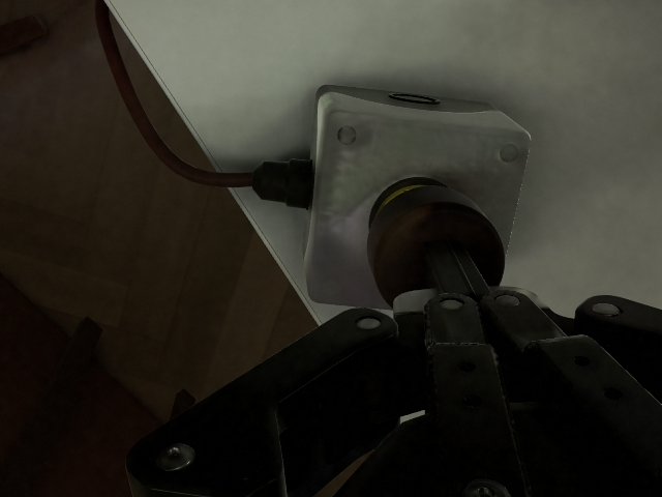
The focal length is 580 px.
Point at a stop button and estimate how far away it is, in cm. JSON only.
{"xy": [369, 172], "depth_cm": 20.3}
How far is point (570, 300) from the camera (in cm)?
28.5
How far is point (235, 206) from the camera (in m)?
1.014
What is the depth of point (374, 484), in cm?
8.1
